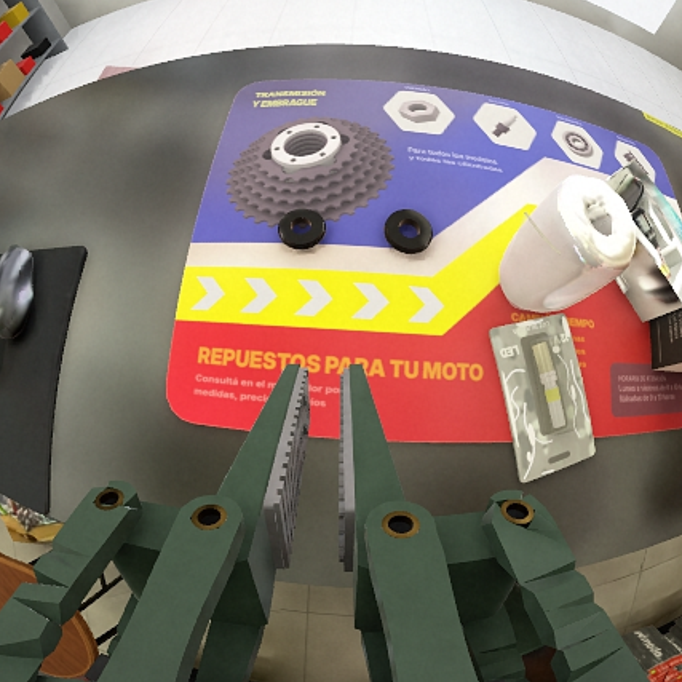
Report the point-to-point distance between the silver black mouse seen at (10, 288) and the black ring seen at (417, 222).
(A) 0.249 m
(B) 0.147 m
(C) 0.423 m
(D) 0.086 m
C
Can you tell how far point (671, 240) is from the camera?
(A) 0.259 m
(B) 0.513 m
A
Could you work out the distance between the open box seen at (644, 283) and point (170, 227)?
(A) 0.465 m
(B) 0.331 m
A
